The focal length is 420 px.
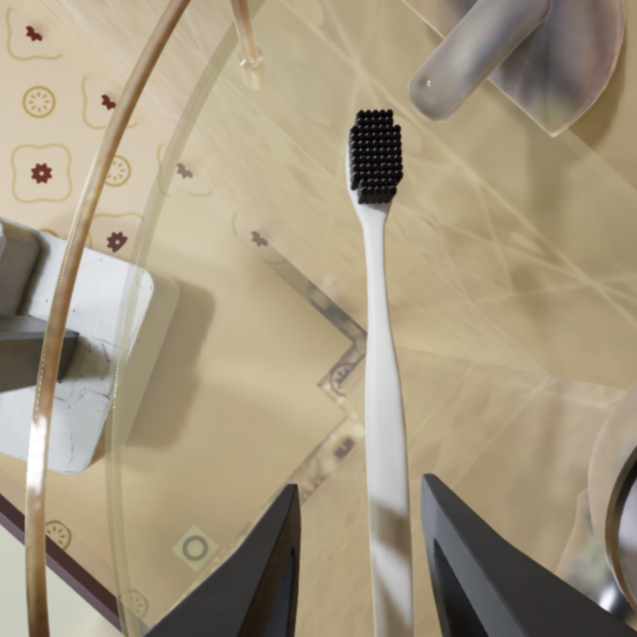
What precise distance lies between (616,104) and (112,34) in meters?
0.607

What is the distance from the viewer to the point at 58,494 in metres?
1.184

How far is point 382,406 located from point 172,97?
590 mm

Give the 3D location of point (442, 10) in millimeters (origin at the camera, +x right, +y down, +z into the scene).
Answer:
(38, -93, 126)

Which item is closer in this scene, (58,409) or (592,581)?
(592,581)

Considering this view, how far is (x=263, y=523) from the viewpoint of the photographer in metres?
0.086

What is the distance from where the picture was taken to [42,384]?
0.280 feet

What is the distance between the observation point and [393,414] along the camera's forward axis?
0.120 metres

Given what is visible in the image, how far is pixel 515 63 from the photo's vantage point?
0.401 ft

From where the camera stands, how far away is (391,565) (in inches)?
4.68

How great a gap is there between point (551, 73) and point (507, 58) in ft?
0.047

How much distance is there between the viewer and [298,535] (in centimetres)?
10.5

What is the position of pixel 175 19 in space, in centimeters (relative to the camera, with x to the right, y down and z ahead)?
(-3.0, -6.3, 8.9)

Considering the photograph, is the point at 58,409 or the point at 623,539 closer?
the point at 623,539

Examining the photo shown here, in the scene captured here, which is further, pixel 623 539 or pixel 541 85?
pixel 541 85

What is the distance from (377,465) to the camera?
11.9 centimetres

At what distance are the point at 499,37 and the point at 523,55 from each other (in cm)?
2.3

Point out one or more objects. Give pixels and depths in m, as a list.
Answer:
- white toothbrush (376, 168): 0.117 m
